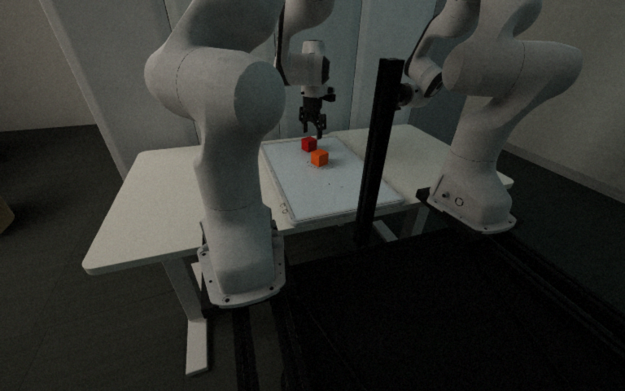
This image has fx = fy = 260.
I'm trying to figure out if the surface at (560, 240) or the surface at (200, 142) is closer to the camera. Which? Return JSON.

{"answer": "surface at (200, 142)"}

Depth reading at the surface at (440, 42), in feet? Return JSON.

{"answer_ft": 4.4}

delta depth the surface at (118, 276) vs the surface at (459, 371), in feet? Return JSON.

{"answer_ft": 3.4}

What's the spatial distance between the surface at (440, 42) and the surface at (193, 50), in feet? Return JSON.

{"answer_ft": 4.7}

